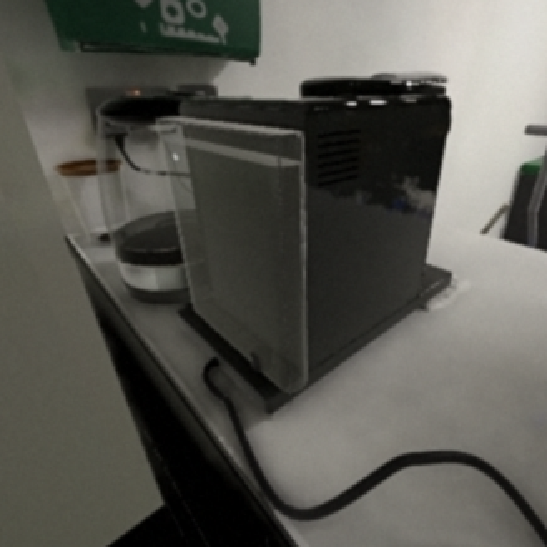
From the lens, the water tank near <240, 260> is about 27 centimetres away.
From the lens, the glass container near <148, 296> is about 45 centimetres away.
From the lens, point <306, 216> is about 23 centimetres away.
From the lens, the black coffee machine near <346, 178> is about 24 centimetres away.
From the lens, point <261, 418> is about 29 centimetres away.
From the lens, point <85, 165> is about 64 centimetres away.
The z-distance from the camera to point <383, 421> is 28 centimetres.
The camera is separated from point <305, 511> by 20 centimetres.
